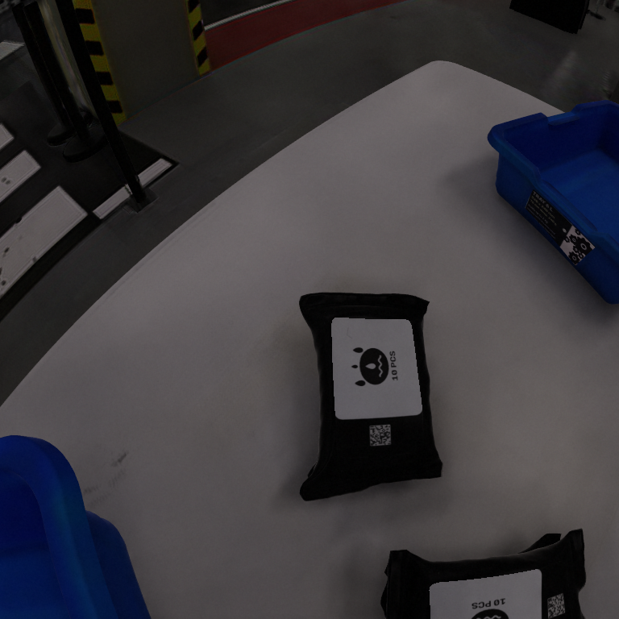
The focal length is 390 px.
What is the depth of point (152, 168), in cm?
154.9
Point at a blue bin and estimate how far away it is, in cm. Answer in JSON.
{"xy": [597, 172], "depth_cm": 46.6}
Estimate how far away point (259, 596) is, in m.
0.211
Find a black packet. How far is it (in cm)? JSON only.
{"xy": [388, 350], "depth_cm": 24.7}
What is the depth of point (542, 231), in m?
0.379
